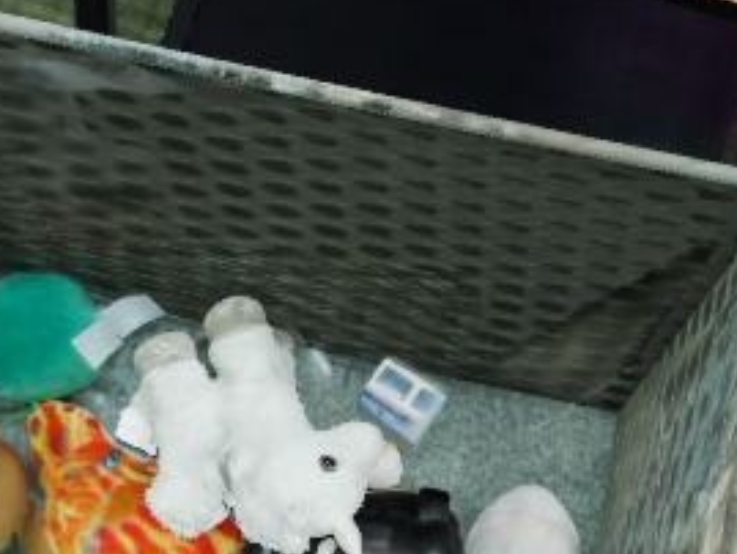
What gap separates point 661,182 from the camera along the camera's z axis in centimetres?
81.8

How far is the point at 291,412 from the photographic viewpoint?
1003 mm

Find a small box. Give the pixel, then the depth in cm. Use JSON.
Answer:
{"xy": [401, 412], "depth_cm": 105.4}

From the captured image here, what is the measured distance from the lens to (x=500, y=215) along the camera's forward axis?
0.882m

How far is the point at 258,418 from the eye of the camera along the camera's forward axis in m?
0.994

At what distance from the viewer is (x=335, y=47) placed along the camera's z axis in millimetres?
1039

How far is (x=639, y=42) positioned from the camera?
1054 millimetres

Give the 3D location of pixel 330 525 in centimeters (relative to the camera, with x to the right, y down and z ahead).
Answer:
(-2.3, 15.1, 95.4)

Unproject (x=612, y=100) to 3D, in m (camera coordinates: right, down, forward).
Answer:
(0.166, -0.121, 1.038)

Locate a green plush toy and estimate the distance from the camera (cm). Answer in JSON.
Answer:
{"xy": [36, 314], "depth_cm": 105.3}

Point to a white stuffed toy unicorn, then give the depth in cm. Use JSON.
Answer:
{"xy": [245, 456], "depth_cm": 99.1}

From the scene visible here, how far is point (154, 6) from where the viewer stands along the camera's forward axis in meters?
1.199

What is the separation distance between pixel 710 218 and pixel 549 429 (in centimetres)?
29.8

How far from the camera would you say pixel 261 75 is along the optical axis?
0.797 metres
